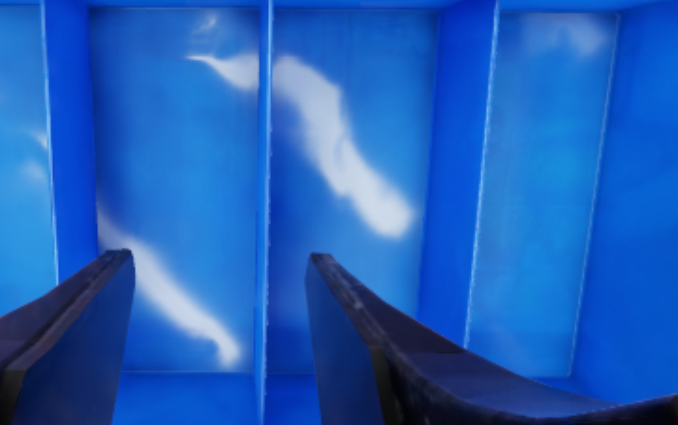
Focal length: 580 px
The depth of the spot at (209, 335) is 29.0 centimeters.
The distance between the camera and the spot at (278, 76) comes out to 27.2 centimeters.
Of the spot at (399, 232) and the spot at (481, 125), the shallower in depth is the spot at (481, 125).
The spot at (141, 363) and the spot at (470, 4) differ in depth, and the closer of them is the spot at (470, 4).
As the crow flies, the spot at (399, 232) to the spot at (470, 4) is 10.8 centimeters.
